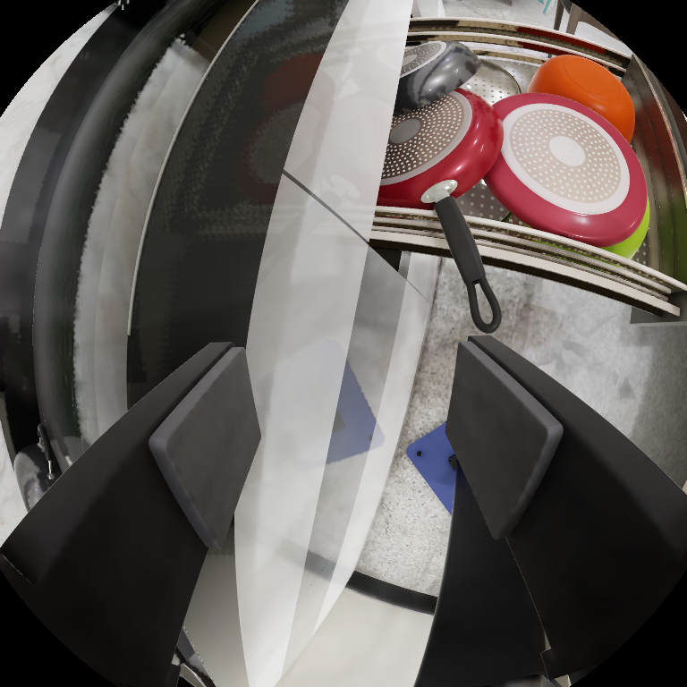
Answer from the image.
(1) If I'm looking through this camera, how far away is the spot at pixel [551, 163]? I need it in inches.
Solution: 9.1 inches or so.
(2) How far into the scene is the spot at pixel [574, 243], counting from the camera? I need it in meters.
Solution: I'd say 0.228 meters.
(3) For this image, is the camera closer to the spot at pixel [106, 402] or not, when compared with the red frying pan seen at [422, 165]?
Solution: Yes
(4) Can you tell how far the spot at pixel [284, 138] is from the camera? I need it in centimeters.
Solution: About 9.5 centimeters.
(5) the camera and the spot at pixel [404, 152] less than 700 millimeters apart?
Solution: Yes
